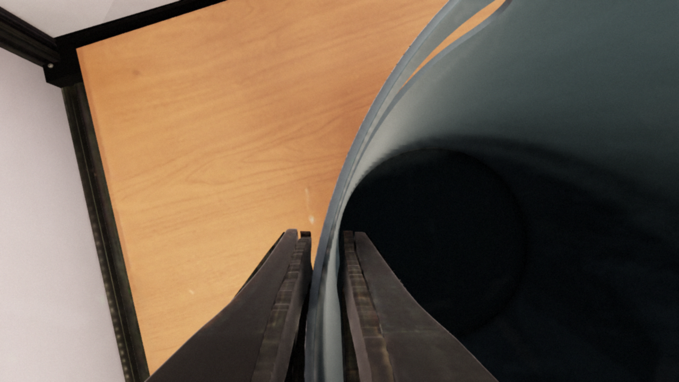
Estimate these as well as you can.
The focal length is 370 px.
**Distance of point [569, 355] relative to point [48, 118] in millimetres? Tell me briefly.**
Straight line: 611 mm.

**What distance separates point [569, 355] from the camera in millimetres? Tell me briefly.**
That's 262 mm.

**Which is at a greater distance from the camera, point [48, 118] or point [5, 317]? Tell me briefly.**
My answer is point [48, 118].

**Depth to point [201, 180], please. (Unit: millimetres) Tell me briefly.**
435 mm or so.

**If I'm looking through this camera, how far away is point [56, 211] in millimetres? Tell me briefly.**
It's 439 mm away.

